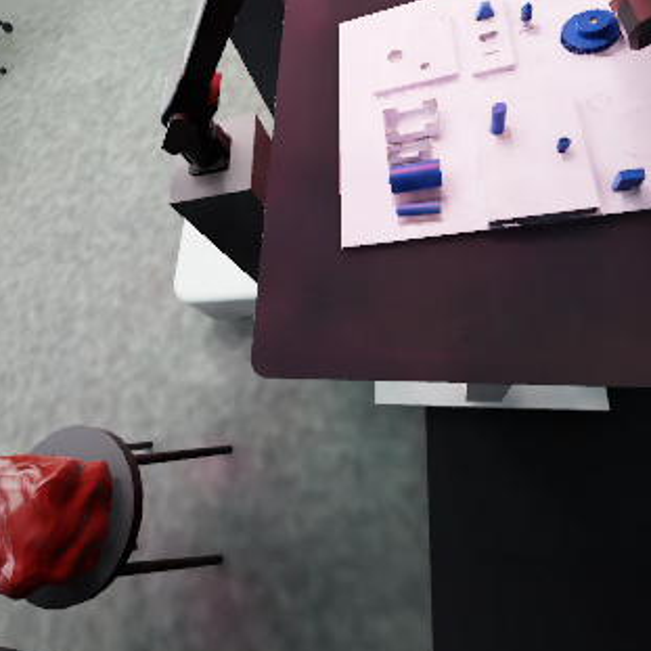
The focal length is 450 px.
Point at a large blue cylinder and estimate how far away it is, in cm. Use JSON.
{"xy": [398, 185], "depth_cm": 53.0}
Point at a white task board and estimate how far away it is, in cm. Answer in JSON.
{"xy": [394, 93], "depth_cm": 61.1}
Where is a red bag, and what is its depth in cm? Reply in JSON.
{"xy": [28, 515], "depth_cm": 71.7}
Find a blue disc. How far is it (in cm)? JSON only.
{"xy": [580, 28], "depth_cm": 52.4}
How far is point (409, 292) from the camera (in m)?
0.51
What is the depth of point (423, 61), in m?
0.60
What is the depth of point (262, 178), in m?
0.70
